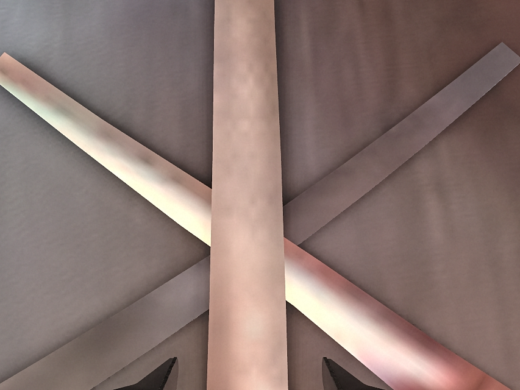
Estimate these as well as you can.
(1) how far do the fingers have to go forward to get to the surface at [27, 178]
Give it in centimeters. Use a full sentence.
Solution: The gripper's remaining advance to be level with the surface at [27, 178] is 6.6 centimeters.
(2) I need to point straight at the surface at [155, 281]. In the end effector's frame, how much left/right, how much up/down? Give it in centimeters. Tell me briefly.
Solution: Move 3.6 centimeters to the left and 1.3 centimeters up.
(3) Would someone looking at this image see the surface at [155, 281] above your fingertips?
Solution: Yes.
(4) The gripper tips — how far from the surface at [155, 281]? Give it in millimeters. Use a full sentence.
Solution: The gap between the jaw tips and the surface at [155, 281] is about 59 millimeters.
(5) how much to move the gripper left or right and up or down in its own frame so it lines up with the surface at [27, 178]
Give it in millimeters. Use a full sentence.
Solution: Move the gripper 90 millimeters to the left and 49 millimeters up.
